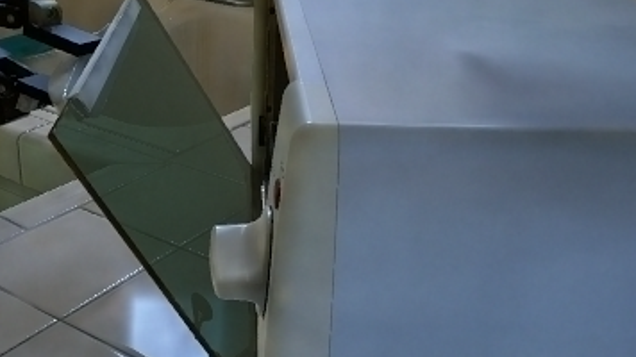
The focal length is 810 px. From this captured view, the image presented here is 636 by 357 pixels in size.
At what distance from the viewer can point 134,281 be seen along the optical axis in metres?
0.539

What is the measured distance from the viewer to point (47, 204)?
631mm

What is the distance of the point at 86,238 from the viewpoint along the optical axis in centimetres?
58.7

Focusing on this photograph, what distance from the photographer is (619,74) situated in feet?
1.085

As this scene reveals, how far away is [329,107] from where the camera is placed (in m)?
0.277

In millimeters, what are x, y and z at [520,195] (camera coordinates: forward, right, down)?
(271, 67, 5)

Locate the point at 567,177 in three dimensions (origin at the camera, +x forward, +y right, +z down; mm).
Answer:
(271, 82, 0)

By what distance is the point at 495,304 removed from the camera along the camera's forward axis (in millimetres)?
282

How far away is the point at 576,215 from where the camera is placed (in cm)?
27.5

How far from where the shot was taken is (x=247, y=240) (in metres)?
0.301
